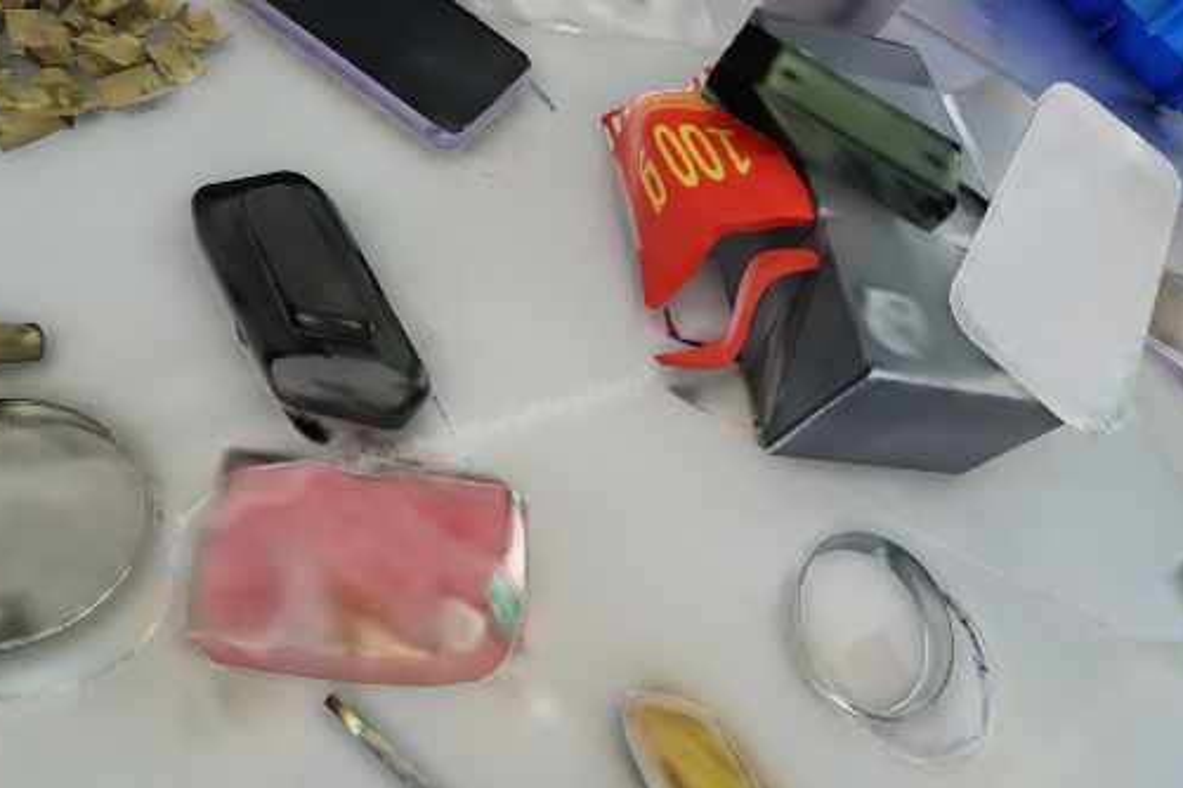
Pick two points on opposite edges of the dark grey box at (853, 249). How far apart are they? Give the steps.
True span ≈ 22.3 cm
Edges: (776, 11), (926, 471)
Apparent span = √((926 - 776)² + (471 - 11)²) = 484 px
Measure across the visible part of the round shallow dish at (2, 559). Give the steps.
True span ≈ 8.4 cm
Edges: (2, 394), (2, 653)
Apparent span = 653 - 394 = 259 px
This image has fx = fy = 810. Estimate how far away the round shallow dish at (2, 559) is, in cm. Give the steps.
Depth = focal length × true span / apparent span = 810 × 8.4 / 259 = 26.3 cm
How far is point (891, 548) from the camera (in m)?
0.358
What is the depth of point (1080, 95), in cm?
42.0
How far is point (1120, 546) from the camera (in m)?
0.424
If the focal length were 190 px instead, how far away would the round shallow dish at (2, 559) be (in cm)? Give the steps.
Depth = focal length × true span / apparent span = 190 × 8.4 / 259 = 6.2 cm
